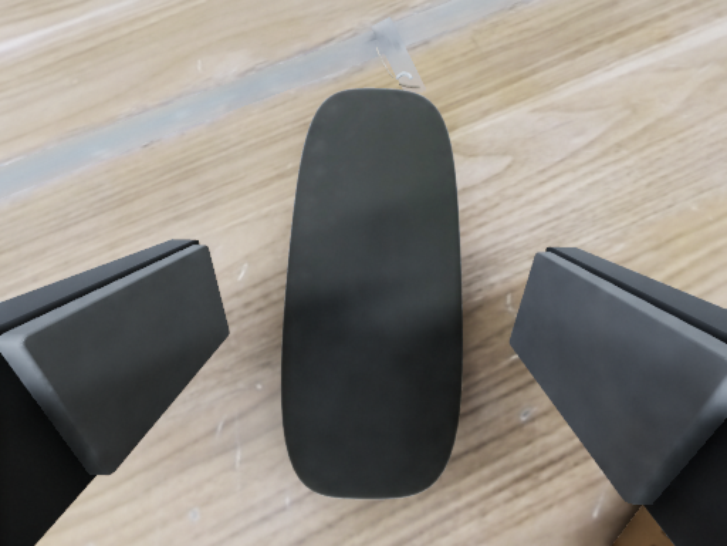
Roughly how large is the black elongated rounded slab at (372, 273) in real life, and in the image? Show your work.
True size ≈ 15.3 cm
Edges: (372, 88), (372, 499)
Size in the image = 499 - 88 = 411 px
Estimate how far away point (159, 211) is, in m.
0.136
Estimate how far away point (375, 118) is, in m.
0.104
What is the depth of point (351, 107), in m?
0.108
